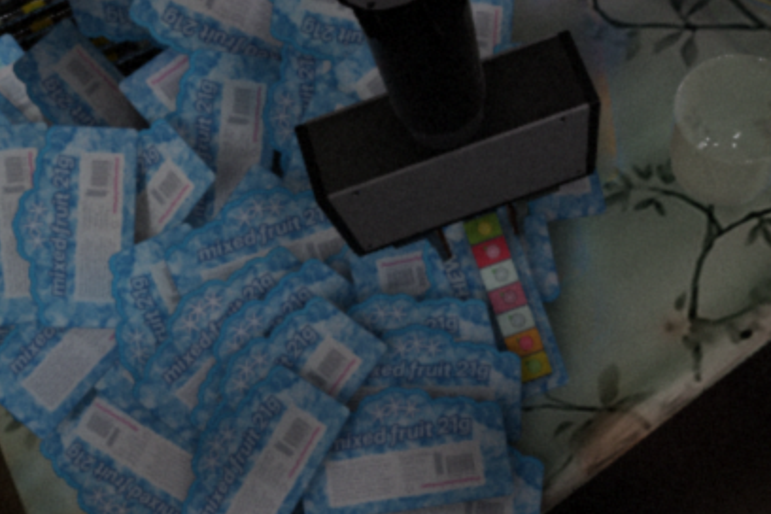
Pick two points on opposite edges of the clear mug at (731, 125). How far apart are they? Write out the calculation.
Physical span: about 10.6 cm
Edges: (697, 198), (763, 58)
Apparent span = sqrt((763 - 697)^2 + (198 - 58)^2) = 155 px
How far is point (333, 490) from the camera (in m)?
0.579
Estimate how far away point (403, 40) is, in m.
0.307
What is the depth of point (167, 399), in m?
0.586
